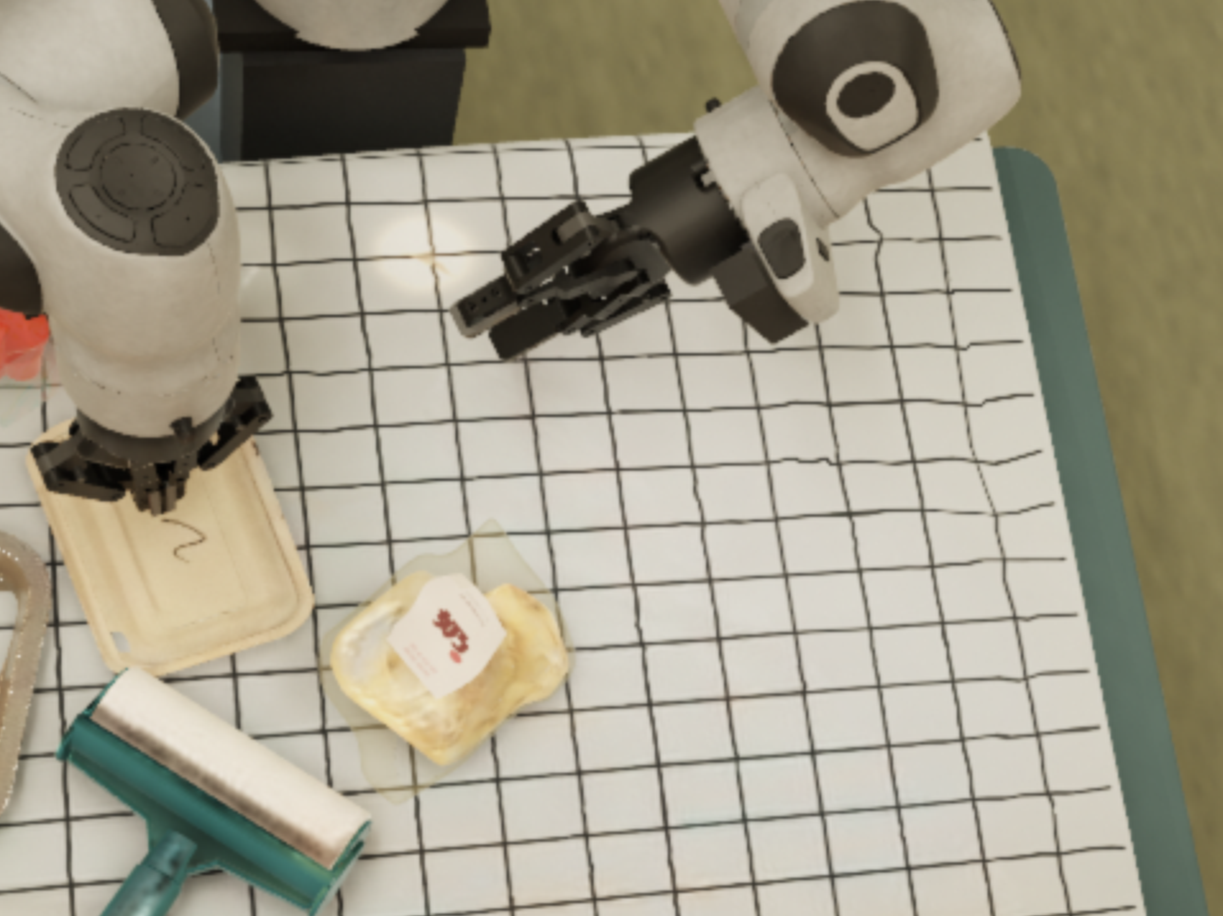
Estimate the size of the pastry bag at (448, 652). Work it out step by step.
Actual size ≈ 14.2 cm
Endpoints: (350, 726), (542, 583)
Size in pixels = √((542 - 350)² + (726 - 583)²) = 239 px
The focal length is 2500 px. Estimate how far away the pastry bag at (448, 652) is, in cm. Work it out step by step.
Depth = focal length × actual size / size in pixels = 2500 × 14.2 / 239 = 148.5 cm
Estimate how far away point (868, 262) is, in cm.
162.8
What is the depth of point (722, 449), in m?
1.554
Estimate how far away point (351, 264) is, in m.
1.539
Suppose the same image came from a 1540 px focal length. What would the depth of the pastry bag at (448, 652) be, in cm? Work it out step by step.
Depth = focal length × actual size / size in pixels = 1540 × 14.2 / 239 = 91.5 cm
